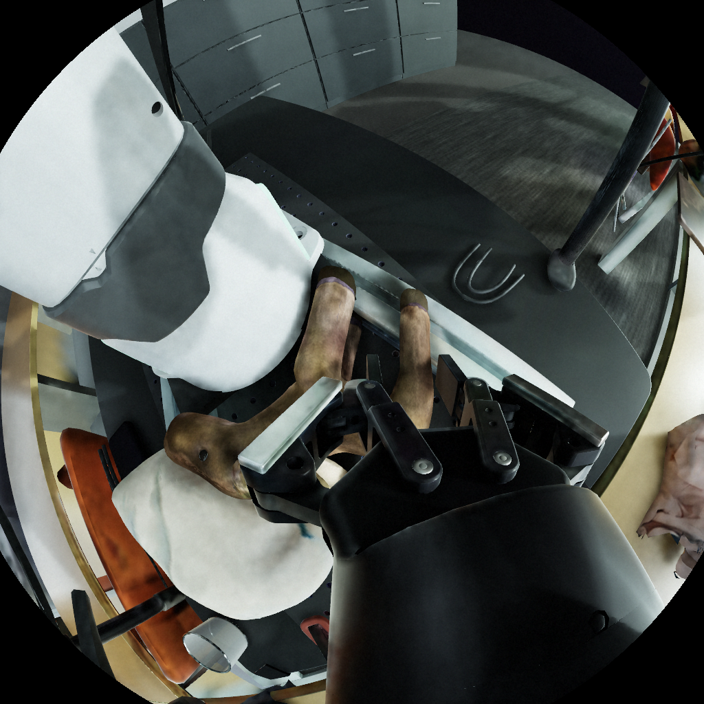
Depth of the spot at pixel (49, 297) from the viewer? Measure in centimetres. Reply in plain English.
The spot at pixel (49, 297) has a depth from the camera of 6 cm.

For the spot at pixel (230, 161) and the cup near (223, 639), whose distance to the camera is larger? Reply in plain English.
For the spot at pixel (230, 161) versus the cup near (223, 639), the deeper object is the spot at pixel (230, 161).

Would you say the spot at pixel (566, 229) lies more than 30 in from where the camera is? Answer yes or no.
Yes.

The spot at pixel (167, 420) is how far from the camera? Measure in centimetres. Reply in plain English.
The camera sees the spot at pixel (167, 420) at a depth of 21 cm.

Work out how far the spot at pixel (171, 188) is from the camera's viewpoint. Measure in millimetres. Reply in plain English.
The distance between the lens and the spot at pixel (171, 188) is 74 mm.

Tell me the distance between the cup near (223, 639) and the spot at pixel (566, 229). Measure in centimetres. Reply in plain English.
A string stretched from the cup near (223, 639) to the spot at pixel (566, 229) would measure 179 cm.

